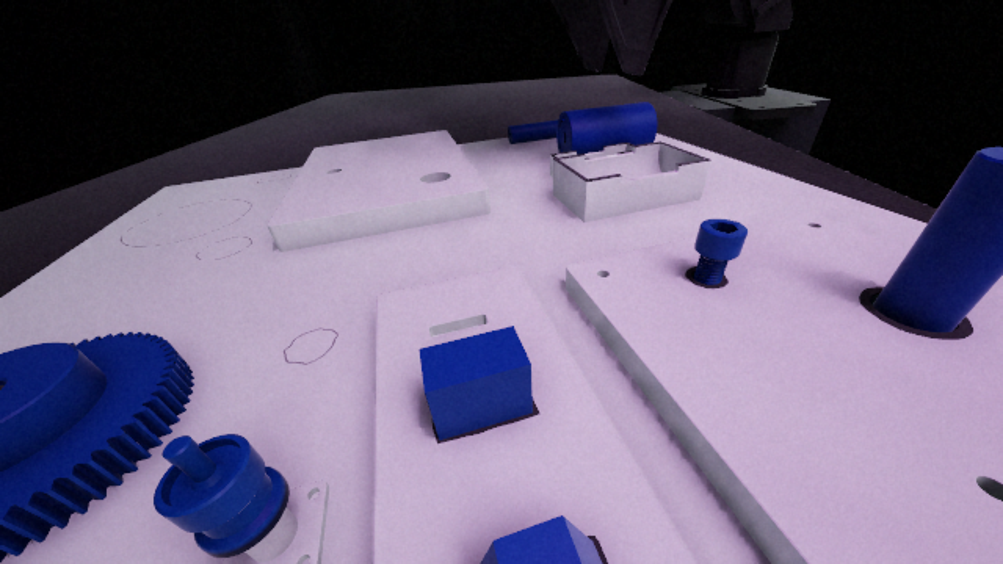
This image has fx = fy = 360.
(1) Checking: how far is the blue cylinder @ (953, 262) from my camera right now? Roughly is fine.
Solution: 8 cm.
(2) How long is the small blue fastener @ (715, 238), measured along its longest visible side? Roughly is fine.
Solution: 2 cm.
